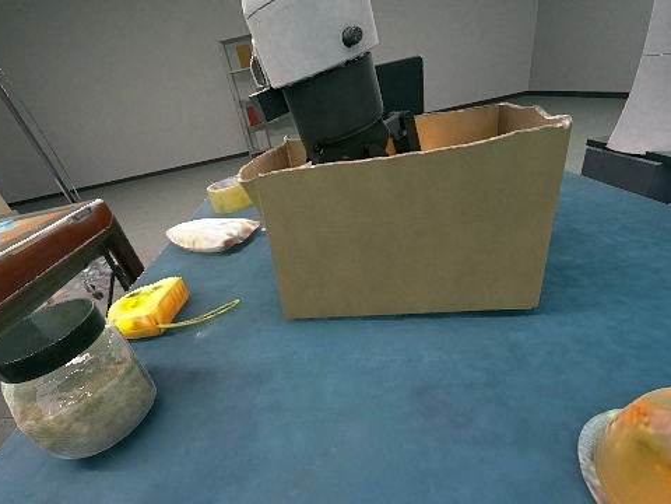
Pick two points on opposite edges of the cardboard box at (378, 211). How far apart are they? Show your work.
Physical size ≈ 21.7 cm
Opposite edges: (260, 216), (556, 204)
Size in pixels = sqrt((556 - 260)^2 + (216 - 204)^2) = 296 px
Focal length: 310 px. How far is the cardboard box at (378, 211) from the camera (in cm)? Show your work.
Depth = focal length * physical size / size in pixels = 310 * 21.7 / 296 = 22.7 cm
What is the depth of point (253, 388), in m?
0.255
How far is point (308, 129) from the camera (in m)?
0.244
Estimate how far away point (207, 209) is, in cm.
72.7
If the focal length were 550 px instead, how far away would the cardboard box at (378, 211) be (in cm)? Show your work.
Depth = focal length * physical size / size in pixels = 550 * 21.7 / 296 = 40.3 cm
